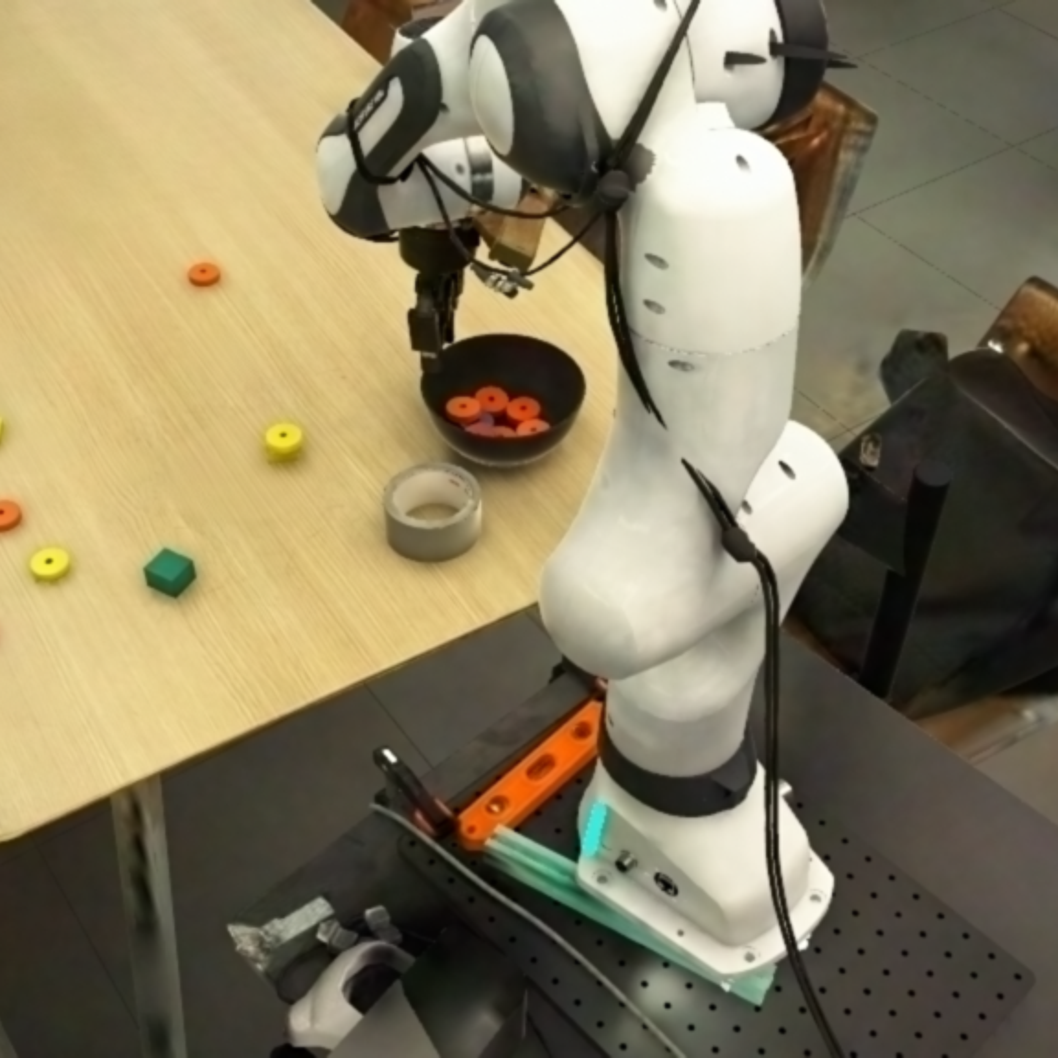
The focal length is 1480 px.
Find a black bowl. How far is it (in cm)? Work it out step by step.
Pixel: (537, 357)
Edges: (422, 399), (584, 399)
Span in pixels = 584 - 422 = 162 px
Actual span ~ 16.9 cm
Depth = focal length * actual span / span in pixels = 1480 * 16.9 / 162 = 154.4 cm
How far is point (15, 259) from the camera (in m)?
1.774
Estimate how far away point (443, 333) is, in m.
1.447
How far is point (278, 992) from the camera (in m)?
1.182
